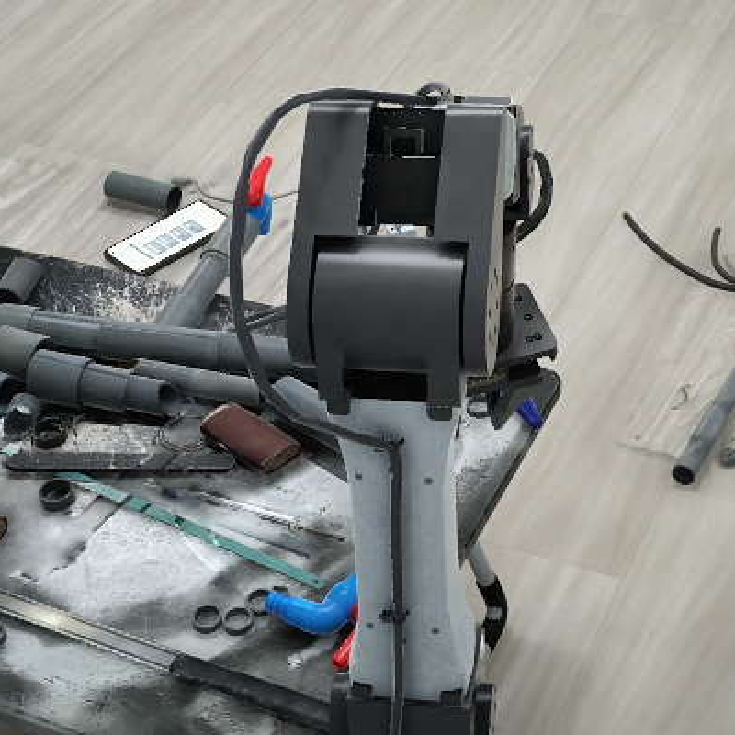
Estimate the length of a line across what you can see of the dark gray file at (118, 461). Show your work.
Physical size ≈ 17.8 cm
Edges: (5, 461), (235, 463)
Apparent size = √((235 − 5)² + (463 − 461)²) = 230 px
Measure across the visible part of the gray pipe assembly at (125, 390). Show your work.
Physical size ≈ 12.4 cm
Edges: (27, 371), (181, 402)
Apparent size = √((181 − 27)² + (402 − 371)²) = 157 px
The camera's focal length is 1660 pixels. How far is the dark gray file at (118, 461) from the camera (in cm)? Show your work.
Depth = focal length × physical size ÷ apparent size = 1660 × 17.8 ÷ 230 = 128.5 cm
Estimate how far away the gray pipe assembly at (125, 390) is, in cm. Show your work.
Depth = focal length × physical size ÷ apparent size = 1660 × 12.4 ÷ 157 = 131.1 cm
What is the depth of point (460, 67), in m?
2.264
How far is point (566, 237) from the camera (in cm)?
193.6
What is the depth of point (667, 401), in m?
1.701
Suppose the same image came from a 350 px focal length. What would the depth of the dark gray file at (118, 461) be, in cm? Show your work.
Depth = focal length × physical size ÷ apparent size = 350 × 17.8 ÷ 230 = 27.1 cm
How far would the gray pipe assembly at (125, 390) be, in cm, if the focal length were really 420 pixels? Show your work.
Depth = focal length × physical size ÷ apparent size = 420 × 12.4 ÷ 157 = 33.2 cm
